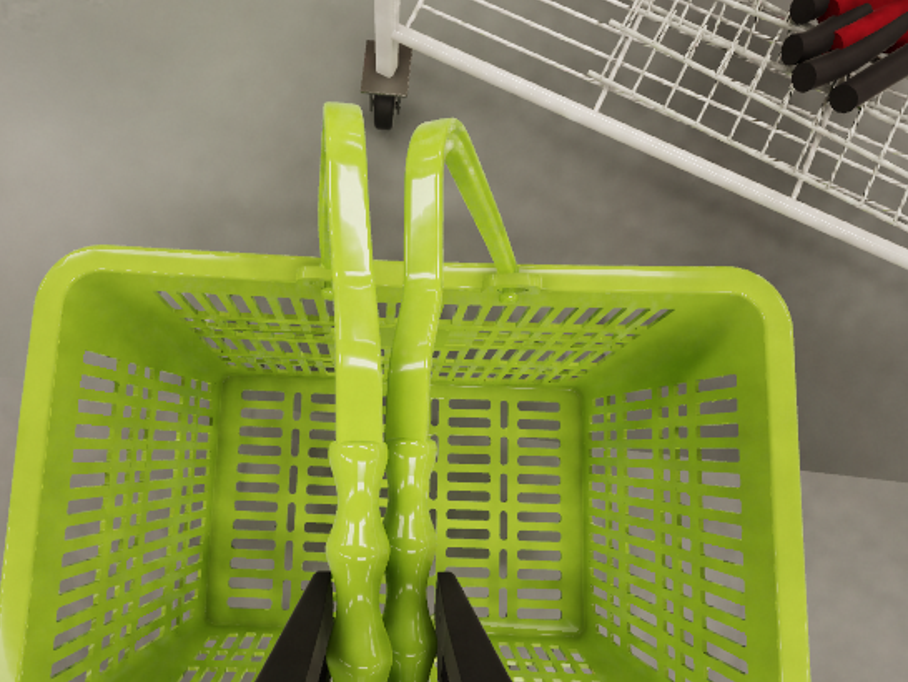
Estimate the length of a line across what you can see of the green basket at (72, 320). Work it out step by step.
Real size ≈ 34.9 cm
Edges: (16, 436), (797, 436)
Size in the image = 797 − 16 = 781 px
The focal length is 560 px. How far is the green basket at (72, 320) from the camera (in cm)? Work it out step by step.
Depth = focal length × real size / size in the image = 560 × 34.9 / 781 = 25.0 cm
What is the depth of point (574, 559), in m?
0.42
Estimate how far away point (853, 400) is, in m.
0.51
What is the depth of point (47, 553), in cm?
25.1
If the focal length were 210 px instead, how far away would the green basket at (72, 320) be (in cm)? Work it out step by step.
Depth = focal length × real size / size in the image = 210 × 34.9 / 781 = 9.4 cm
